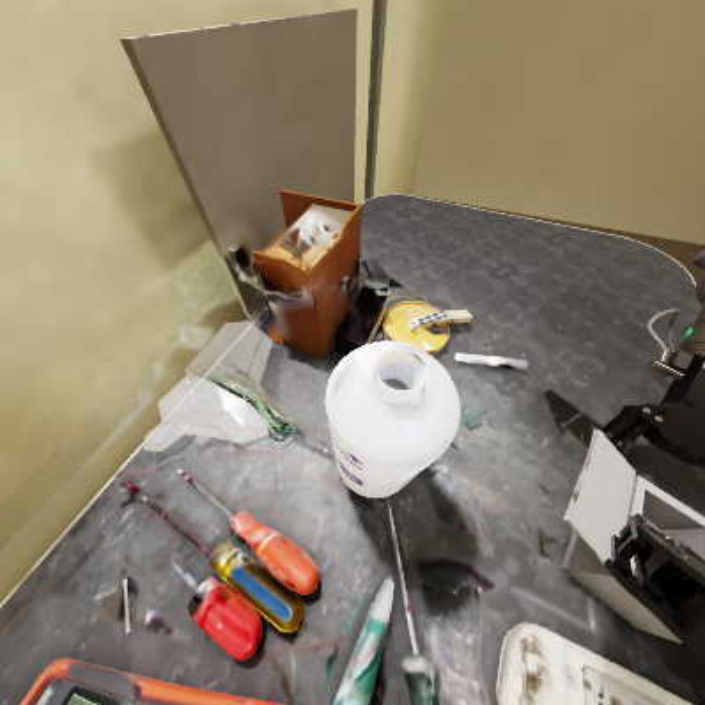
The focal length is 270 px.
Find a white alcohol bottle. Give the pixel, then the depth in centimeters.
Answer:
[385, 390], 15.0 centimeters

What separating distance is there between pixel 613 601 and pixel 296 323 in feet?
1.30

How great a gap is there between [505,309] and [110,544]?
60.6cm

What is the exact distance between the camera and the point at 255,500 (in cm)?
31.2

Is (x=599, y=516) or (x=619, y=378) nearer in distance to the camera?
(x=599, y=516)

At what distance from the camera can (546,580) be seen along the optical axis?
0.29m

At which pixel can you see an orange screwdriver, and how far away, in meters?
(291,573), 0.260 meters

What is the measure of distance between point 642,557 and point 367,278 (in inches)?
16.43

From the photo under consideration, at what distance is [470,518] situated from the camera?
311mm

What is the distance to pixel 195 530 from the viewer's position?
0.972 ft

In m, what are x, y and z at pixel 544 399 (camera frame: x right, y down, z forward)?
(0.253, 0.052, 0.382)

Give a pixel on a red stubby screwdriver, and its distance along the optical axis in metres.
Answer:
[227,626], 0.243 metres

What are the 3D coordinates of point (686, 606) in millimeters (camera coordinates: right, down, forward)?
(132, 98, 128)

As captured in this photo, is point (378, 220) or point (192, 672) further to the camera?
point (378, 220)

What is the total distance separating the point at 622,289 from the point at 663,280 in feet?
0.29

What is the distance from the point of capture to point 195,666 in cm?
25.1

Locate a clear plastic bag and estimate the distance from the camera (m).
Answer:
[232, 367], 0.334 m

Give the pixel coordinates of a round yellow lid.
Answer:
[406,310]

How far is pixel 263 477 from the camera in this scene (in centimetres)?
32.4

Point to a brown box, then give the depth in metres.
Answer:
(316, 309), 0.307 metres

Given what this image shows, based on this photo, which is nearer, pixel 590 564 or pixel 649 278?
pixel 590 564

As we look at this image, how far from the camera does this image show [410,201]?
66.5 cm

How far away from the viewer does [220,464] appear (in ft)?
1.08
